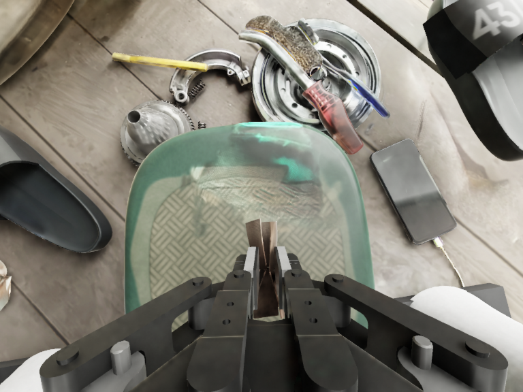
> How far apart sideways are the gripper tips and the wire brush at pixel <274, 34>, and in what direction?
1.3 centimetres to the right
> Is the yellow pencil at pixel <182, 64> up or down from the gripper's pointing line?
up
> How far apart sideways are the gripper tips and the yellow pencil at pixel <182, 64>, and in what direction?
12.2 centimetres to the left
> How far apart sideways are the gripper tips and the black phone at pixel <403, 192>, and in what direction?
20.4 centimetres to the right
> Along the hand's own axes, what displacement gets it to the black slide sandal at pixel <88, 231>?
24.8 centimetres to the left, 2.9 centimetres down and 16.8 centimetres forward
